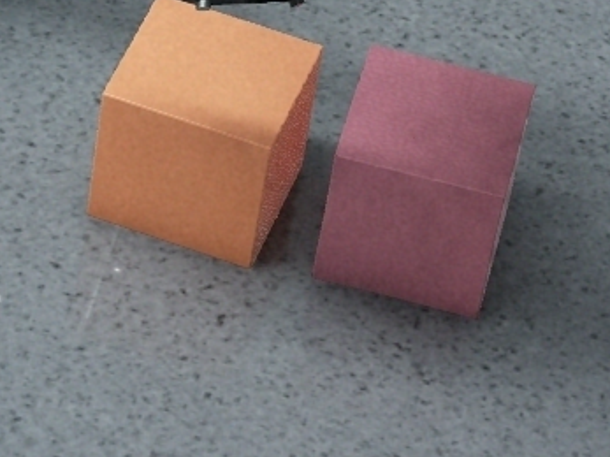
The spot at x=123, y=148 to the pink block at x=456, y=188, how far? Use feet.
Best guess: 0.4 feet.
Where along the depth axis is the orange block at x=213, y=141, counting from the camera? Use feet.
That's 4.6 feet.
Now find how far the spot at x=484, y=101 is from the orange block at x=213, y=141. Use feet.
0.3 feet or so.
